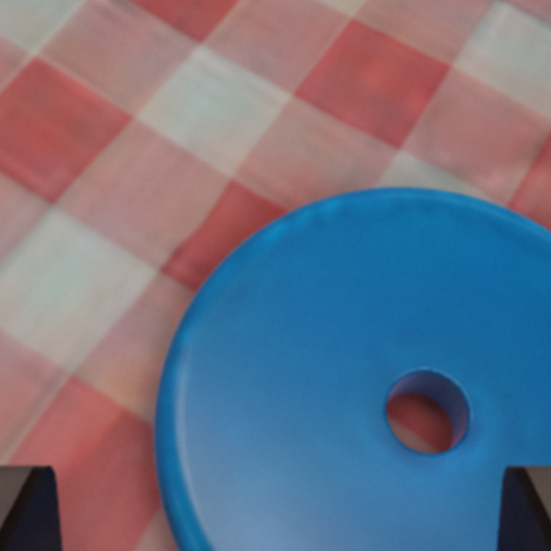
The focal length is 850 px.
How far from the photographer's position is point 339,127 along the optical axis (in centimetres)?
21.7

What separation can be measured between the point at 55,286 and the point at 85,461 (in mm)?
41

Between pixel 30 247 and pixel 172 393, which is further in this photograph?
pixel 30 247

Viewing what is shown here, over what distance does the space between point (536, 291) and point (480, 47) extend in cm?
8.3

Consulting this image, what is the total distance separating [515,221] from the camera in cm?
18.8

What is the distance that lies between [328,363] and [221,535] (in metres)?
0.04

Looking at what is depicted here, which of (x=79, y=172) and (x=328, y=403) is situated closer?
(x=328, y=403)

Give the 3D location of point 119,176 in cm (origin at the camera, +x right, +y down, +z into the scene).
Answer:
(-3.9, -2.5, 20.9)

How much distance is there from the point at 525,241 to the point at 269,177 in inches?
2.52

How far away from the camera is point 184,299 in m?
0.20

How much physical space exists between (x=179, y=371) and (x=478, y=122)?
0.10 m

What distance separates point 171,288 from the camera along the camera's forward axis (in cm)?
19.6

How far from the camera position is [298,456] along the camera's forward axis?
164 millimetres

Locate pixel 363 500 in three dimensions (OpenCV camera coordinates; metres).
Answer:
(0.016, 0.042, 0.161)

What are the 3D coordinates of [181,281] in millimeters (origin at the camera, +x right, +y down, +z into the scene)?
(-22, 1, 197)

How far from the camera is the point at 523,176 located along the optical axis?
213mm

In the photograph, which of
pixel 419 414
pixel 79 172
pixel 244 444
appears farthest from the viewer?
pixel 79 172

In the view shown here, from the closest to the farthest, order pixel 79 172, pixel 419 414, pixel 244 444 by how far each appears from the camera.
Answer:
pixel 244 444, pixel 419 414, pixel 79 172

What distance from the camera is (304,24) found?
0.23 metres

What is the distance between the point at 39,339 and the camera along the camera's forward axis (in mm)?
190

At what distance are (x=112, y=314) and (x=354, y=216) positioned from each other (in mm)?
59

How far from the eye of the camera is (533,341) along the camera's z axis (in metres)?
0.18
